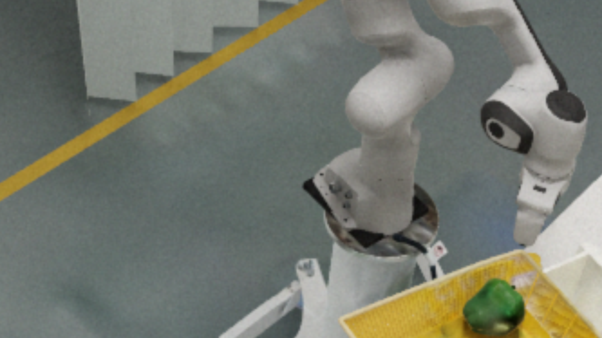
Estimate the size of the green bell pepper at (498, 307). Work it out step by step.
Physical size ≈ 8.8 cm
Edge pixels: (474, 332), (515, 291)
Size in pixels = √((515 - 474)² + (332 - 291)²) = 58 px
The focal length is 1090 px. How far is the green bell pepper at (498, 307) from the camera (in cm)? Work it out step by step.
Distance from the camera = focal length × physical size / size in pixels = 1090 × 8.8 / 58 = 165.4 cm
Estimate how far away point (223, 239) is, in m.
3.138
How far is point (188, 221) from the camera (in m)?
3.165
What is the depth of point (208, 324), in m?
2.939
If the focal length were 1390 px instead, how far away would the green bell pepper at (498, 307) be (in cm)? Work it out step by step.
Distance from the camera = focal length × physical size / size in pixels = 1390 × 8.8 / 58 = 210.9 cm
